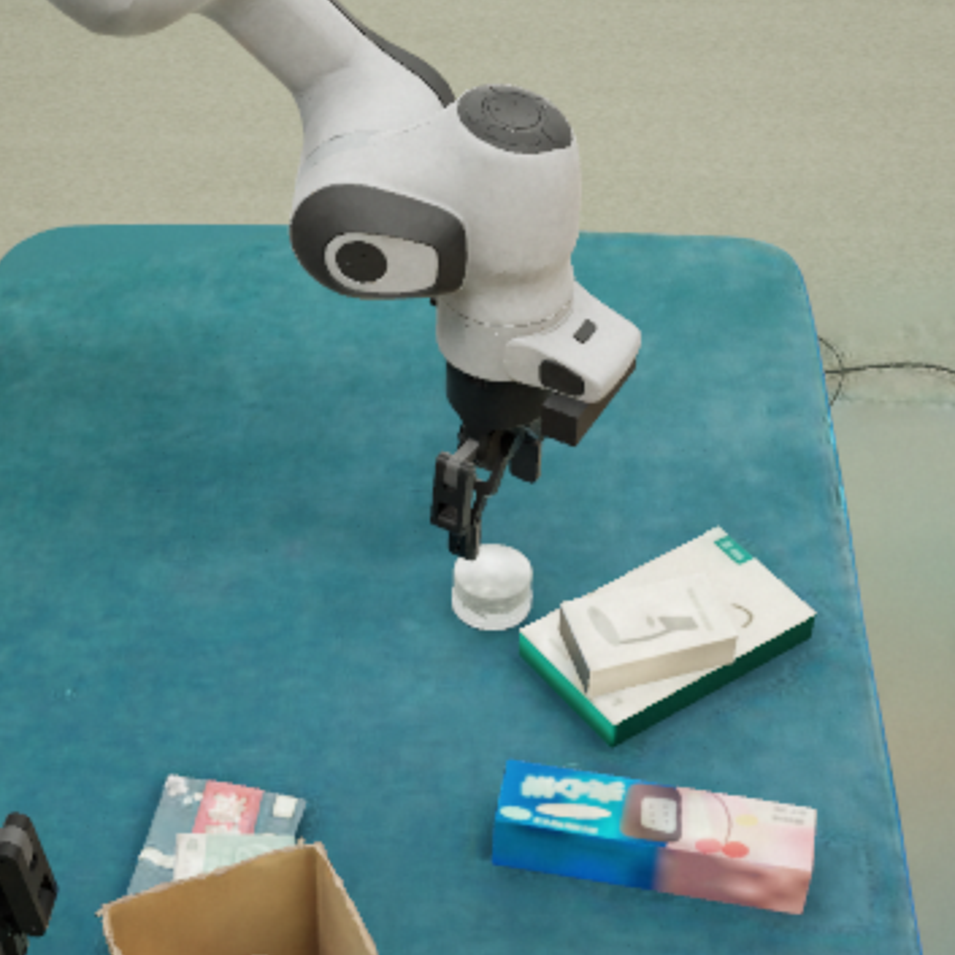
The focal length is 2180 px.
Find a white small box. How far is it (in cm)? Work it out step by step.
Position in the image: (693, 639)
Endpoints: (568, 652), (726, 614)
Size in pixels = √((726 − 568)² + (652 − 614)²) = 163 px
True size ≈ 11.5 cm
Depth = focal length × true size ÷ size in pixels = 2180 × 11.5 ÷ 163 = 153.8 cm
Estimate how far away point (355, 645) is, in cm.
158.4
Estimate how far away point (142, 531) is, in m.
1.661
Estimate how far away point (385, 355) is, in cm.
181.0
